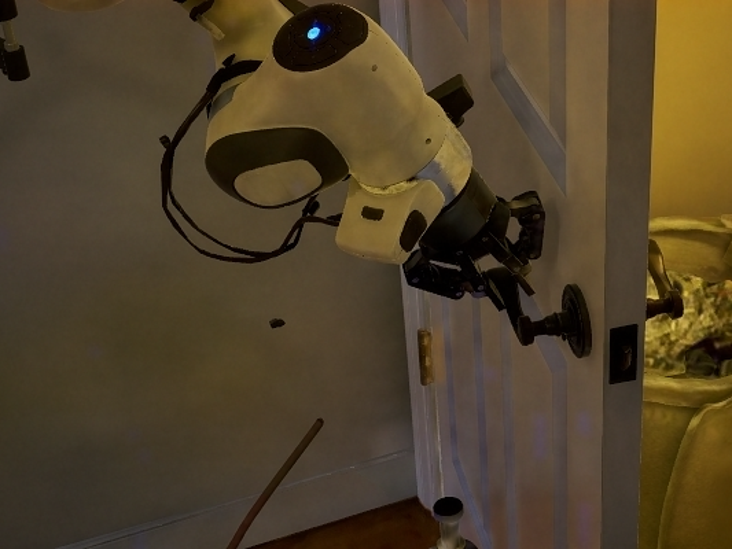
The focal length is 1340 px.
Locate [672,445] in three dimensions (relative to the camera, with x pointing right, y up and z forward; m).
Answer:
(0.419, -0.234, 1.832)

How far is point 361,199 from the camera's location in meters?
1.058

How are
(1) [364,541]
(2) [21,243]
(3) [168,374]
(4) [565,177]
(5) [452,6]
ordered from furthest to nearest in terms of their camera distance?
1. (1) [364,541]
2. (3) [168,374]
3. (2) [21,243]
4. (5) [452,6]
5. (4) [565,177]

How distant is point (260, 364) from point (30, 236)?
426 mm

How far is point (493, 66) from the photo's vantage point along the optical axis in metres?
1.330

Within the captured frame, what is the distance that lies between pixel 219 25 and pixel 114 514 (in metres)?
1.239

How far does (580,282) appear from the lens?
112.9 cm

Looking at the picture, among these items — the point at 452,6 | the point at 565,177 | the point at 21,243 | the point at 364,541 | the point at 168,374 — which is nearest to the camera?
the point at 565,177

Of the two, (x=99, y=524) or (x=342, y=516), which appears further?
(x=342, y=516)

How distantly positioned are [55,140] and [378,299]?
1.892ft

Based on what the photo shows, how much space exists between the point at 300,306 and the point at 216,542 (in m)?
0.458

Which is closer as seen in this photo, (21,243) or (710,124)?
(21,243)

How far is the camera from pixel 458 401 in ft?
6.241

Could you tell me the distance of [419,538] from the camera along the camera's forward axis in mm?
2237

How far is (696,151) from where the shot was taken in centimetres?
216.7

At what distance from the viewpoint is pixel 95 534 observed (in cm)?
212.7

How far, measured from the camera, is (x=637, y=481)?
3.858 ft

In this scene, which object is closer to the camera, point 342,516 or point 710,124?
point 710,124

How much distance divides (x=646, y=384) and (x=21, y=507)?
96.5cm

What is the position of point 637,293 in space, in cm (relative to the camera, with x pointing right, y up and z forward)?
(21.7, -1.5, 106.8)

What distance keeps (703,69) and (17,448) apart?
1.203 meters

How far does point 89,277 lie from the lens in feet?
6.234

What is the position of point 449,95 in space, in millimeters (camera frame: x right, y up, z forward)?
(70, 150, 1118)
